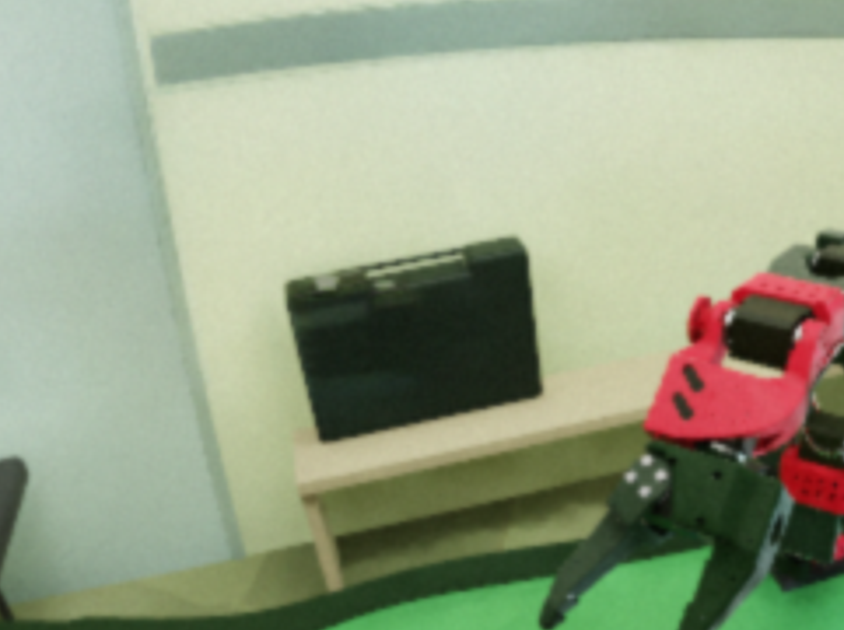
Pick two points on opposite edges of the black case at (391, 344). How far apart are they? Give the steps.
Actual span ≈ 41.3 cm
Edge pixels: (301, 362), (535, 316)
Apparent span = √((535 - 301)² + (362 - 316)²) = 238 px
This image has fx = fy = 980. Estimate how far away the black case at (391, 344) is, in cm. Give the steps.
Depth = focal length · actual span / apparent span = 980 · 41.3 / 238 = 170.1 cm
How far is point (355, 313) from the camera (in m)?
1.62
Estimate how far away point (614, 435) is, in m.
2.03
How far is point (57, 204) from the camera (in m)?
1.51
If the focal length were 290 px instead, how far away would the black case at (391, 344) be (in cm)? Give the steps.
Depth = focal length · actual span / apparent span = 290 · 41.3 / 238 = 50.3 cm
